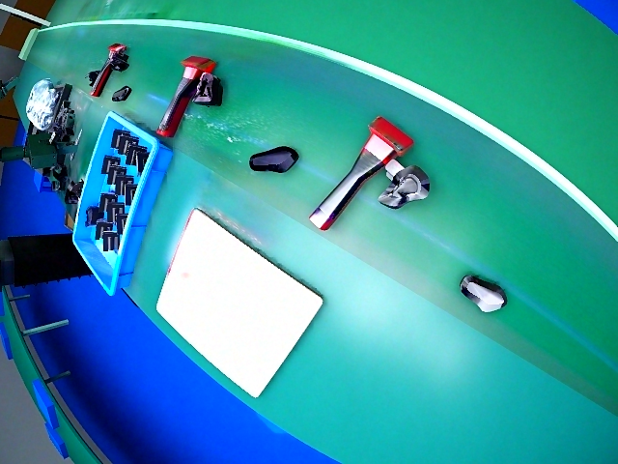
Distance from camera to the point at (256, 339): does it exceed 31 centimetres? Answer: Yes
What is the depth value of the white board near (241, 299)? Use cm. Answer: 53.1 centimetres
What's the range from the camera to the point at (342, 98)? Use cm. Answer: 47.3 centimetres
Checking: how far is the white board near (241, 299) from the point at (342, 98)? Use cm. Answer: 43.6 centimetres
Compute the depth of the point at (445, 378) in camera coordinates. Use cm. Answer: 42.9 centimetres
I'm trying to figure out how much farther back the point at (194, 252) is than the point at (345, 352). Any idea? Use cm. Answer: 7.5 centimetres
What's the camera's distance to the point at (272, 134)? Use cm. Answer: 51.8 centimetres
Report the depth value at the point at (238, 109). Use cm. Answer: 54.1 centimetres
